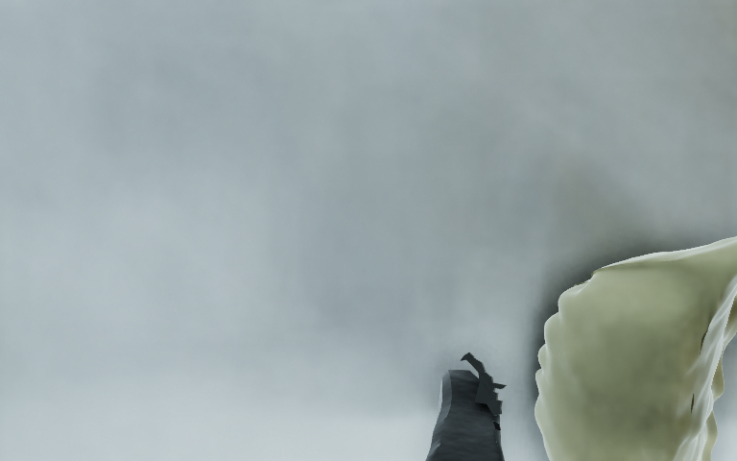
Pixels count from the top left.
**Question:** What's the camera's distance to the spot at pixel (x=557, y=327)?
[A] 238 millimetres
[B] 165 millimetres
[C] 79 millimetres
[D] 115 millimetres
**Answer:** [D]

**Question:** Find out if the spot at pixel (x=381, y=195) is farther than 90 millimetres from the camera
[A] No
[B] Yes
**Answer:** [B]

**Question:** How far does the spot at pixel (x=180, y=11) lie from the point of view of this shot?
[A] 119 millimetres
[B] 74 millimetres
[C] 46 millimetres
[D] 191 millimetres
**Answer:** [A]

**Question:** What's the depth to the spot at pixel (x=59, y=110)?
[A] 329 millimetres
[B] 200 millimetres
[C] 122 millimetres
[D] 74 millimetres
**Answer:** [C]

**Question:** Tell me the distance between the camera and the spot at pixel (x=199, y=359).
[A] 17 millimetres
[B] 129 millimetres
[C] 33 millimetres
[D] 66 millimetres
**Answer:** [B]

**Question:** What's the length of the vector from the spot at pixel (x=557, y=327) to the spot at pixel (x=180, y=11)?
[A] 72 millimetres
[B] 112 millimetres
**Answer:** [A]

